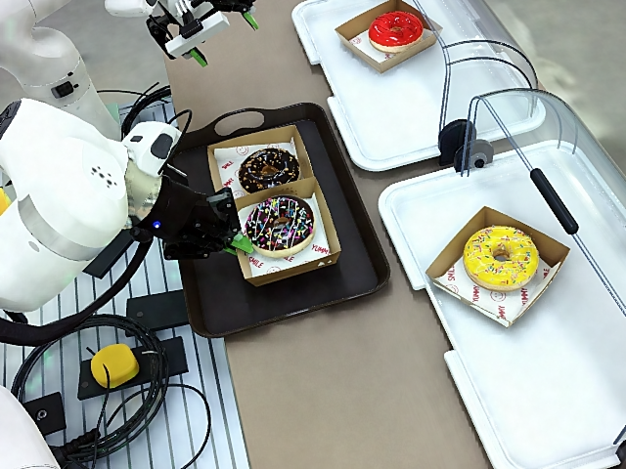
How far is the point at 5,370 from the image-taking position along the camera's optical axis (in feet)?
3.585

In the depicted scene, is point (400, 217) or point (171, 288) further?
point (171, 288)

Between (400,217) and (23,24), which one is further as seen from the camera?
(23,24)

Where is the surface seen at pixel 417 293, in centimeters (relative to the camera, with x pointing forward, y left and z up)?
(94.0, -13.9, -7.9)

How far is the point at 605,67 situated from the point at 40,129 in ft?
7.430

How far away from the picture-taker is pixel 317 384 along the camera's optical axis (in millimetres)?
875

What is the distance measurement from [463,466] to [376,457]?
0.098m

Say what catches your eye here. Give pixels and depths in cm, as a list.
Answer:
- brown cardboard box (307, 189): 99.7 cm
- yellow block (114, 363): 103.6 cm
- donut packaging (465, 286): 92.4 cm
- yellow donut (478, 268): 90.6 cm
- chocolate donut (255, 224): 94.7 cm

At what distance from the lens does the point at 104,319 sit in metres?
1.105

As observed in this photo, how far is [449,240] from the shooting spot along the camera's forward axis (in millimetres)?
980

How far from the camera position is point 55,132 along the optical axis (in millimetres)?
707

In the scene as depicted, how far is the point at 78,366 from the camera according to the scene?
108.3 cm

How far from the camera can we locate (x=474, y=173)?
1024 mm

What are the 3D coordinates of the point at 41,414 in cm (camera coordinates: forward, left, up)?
(103.7, 39.8, -26.5)

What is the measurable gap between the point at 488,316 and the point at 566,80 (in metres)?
1.829

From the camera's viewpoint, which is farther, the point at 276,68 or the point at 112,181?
the point at 276,68

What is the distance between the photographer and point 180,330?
3.619ft

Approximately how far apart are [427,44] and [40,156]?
0.763 m
